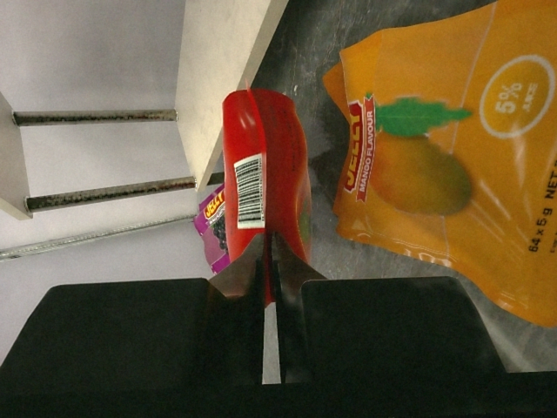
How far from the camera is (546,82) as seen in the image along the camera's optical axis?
3.61 inches

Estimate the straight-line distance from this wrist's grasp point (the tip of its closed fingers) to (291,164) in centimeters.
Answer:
4.8

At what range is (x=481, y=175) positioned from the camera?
10.9cm

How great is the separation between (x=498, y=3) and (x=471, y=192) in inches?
2.86

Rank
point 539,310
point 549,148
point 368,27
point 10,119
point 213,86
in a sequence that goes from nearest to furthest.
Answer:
point 549,148
point 539,310
point 368,27
point 213,86
point 10,119

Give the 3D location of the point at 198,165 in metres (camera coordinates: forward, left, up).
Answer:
(0.509, 0.149, 0.081)

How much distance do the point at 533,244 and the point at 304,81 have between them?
25.6cm

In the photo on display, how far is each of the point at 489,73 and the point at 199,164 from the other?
45.8 cm

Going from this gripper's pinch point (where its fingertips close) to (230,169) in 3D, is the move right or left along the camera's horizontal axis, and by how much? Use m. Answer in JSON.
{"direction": "left", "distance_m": 0.026}

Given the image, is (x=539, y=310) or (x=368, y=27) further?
(x=368, y=27)

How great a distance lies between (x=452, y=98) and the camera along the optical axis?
4.53 inches

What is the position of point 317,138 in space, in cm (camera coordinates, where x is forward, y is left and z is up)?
(29.8, -4.2, 7.8)

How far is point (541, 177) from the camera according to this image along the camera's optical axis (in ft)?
0.321

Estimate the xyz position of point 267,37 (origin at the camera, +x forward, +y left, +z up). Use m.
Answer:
(0.244, 0.010, 0.154)

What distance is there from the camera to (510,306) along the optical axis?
124 millimetres

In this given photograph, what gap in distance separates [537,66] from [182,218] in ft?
3.142

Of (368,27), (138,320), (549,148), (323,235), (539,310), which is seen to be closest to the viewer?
(138,320)

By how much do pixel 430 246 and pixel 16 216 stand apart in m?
0.555

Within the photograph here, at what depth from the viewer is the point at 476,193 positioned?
0.369 feet

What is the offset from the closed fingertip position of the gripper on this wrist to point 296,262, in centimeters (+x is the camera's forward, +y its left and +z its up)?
(-4.7, -1.3, -0.7)

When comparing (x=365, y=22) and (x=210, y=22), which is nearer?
(x=365, y=22)

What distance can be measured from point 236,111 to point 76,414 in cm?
16.6

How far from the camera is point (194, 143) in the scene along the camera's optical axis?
50.4cm

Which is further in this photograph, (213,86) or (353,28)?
(213,86)

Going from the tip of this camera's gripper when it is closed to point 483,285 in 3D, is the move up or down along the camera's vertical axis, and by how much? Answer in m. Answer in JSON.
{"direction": "down", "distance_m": 0.026}

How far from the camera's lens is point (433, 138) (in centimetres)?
12.4

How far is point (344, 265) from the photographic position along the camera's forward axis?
0.300 metres
